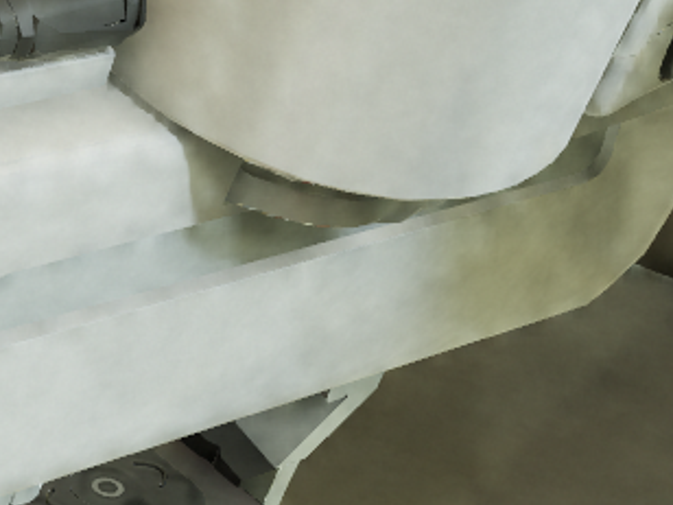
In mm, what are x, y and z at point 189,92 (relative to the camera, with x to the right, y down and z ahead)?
(-21, -23, 382)

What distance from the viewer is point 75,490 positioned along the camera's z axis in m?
0.482

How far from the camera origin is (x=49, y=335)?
0.398m

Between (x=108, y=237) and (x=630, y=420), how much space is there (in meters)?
0.272

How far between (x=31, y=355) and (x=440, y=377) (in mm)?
250

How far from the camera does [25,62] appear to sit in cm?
37.6

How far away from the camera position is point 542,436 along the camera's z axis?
62.4cm

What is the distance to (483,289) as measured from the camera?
479mm

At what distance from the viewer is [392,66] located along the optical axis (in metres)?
0.373

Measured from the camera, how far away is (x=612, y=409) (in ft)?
2.102

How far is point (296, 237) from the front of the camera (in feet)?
1.412

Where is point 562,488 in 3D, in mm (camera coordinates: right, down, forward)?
(51, 53, 607)

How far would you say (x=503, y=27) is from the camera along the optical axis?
14.66 inches

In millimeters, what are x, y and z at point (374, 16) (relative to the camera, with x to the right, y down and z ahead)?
(5, -32, 368)
